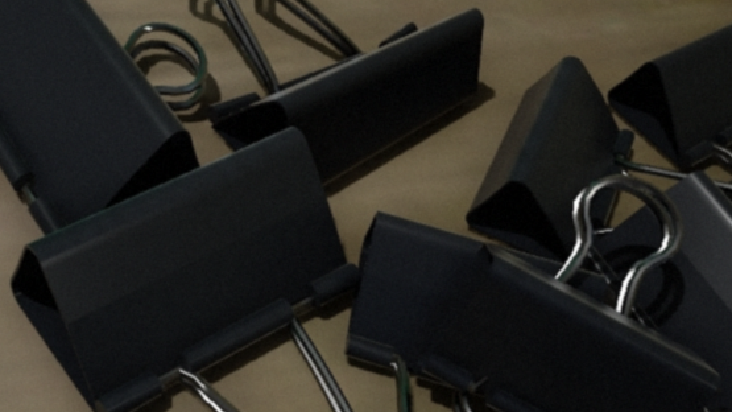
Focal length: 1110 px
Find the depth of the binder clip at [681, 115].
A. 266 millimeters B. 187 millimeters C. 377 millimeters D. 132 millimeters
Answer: B
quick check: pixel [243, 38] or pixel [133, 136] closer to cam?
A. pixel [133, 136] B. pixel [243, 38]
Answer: A
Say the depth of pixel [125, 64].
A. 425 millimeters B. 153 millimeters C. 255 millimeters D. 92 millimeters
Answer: B
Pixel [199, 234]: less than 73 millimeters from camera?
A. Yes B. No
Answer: B
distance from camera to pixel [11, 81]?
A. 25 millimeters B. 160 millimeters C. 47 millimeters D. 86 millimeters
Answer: B
